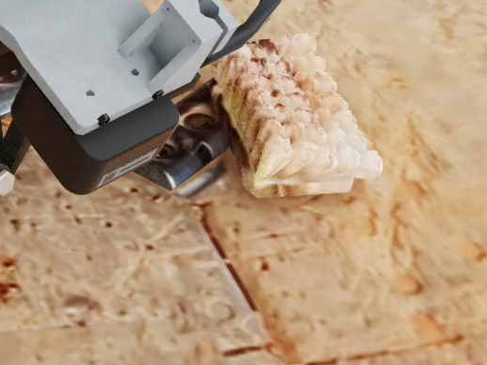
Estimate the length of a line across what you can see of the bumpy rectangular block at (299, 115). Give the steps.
Real size ≈ 5.3 cm
Opposite edges: (230, 149), (340, 96)
Size in pixels = √((340 - 230)² + (149 - 96)²) = 122 px
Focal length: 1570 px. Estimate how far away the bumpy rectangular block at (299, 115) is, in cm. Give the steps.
Depth = focal length × real size / size in pixels = 1570 × 5.3 / 122 = 68.2 cm
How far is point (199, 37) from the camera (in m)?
0.51
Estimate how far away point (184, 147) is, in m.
0.65
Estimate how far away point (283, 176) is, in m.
0.63
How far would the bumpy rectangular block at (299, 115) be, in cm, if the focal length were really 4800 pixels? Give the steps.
Depth = focal length × real size / size in pixels = 4800 × 5.3 / 122 = 208.5 cm
